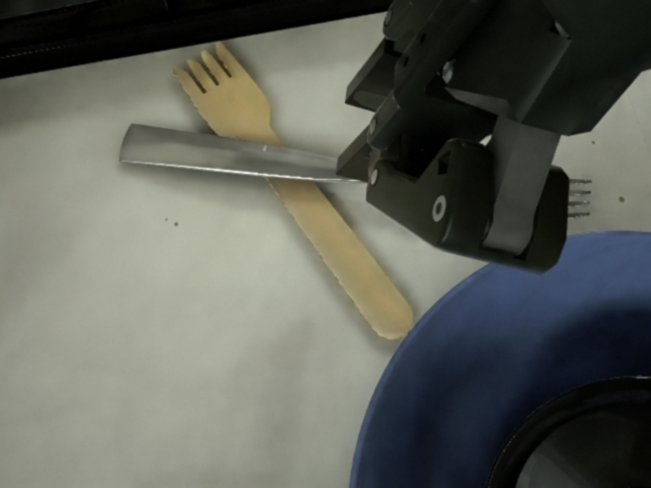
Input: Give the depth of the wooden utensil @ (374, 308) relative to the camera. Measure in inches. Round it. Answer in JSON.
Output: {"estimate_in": 10}
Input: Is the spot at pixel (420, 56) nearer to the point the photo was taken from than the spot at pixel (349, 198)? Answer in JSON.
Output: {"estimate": true}
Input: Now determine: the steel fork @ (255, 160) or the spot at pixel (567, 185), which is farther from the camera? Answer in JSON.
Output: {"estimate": "steel fork @ (255, 160)"}
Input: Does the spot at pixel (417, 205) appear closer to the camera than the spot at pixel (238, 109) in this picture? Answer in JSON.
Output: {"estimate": true}
